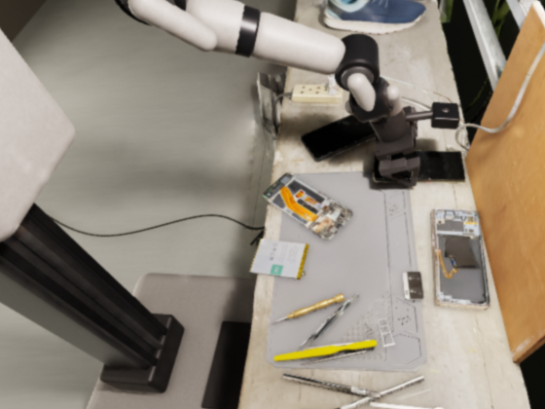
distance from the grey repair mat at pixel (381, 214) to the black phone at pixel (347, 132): 212 mm
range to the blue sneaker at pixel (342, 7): 1104 mm
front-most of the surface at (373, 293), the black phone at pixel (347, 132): The surface at (373, 293)
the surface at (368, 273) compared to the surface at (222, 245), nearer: The surface at (368, 273)
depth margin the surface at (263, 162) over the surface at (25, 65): 1205 mm
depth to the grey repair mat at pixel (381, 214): 723 mm
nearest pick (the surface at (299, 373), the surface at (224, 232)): The surface at (299, 373)
